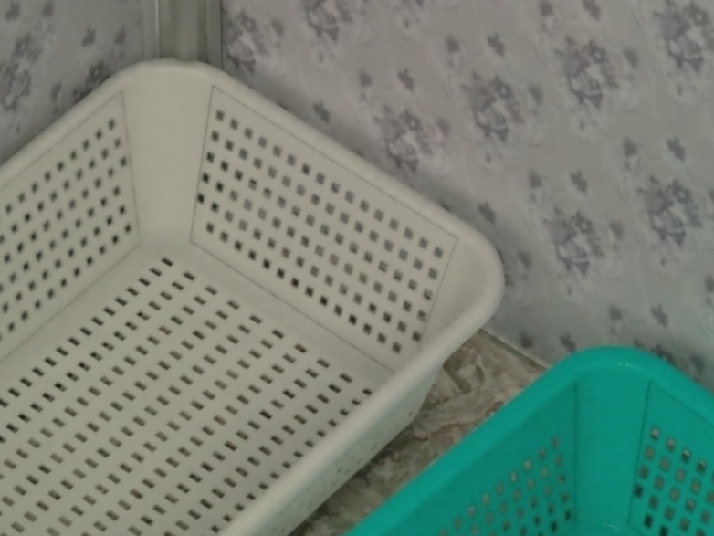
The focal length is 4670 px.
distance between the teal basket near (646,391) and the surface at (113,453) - 0.30 m
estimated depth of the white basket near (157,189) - 2.58 m
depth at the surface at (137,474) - 2.49 m
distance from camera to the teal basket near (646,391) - 2.41 m
